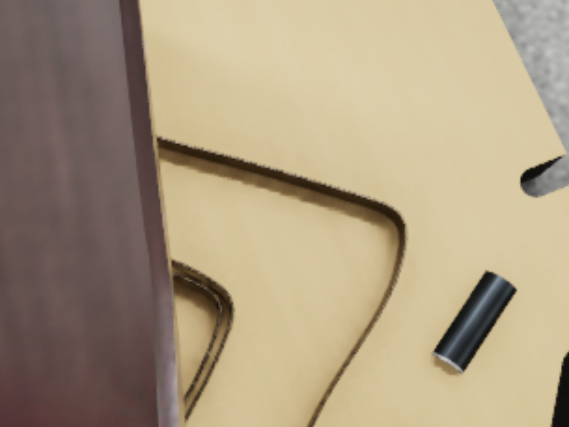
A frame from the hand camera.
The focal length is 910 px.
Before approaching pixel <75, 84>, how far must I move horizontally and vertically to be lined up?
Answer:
Left 0.014 meters, up 0.025 meters.
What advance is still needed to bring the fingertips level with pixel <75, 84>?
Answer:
0.062 meters.
